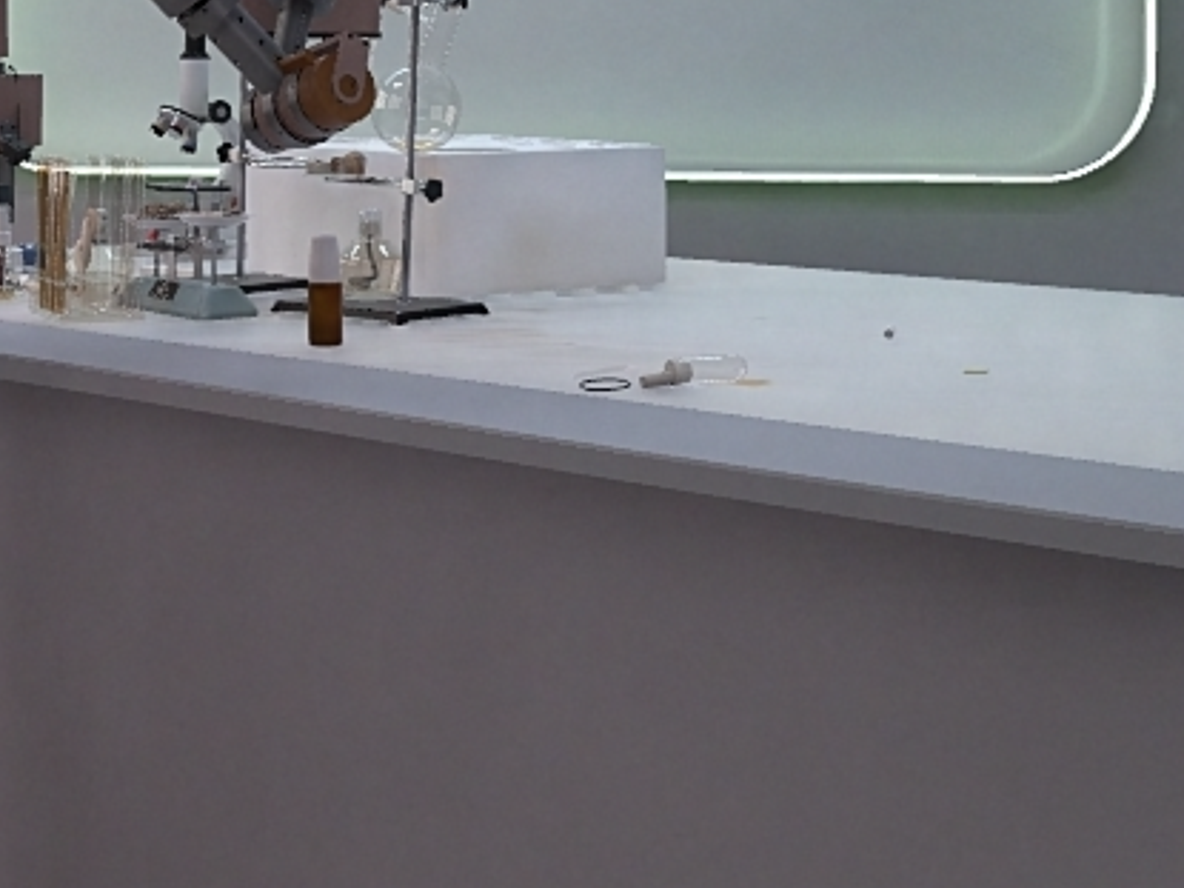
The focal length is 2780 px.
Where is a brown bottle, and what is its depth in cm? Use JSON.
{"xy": [320, 309], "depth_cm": 256.1}
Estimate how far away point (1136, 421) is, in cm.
205.7
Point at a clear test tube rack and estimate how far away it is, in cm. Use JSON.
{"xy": [104, 306], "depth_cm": 278.9}
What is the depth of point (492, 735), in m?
2.29
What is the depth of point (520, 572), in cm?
225.2
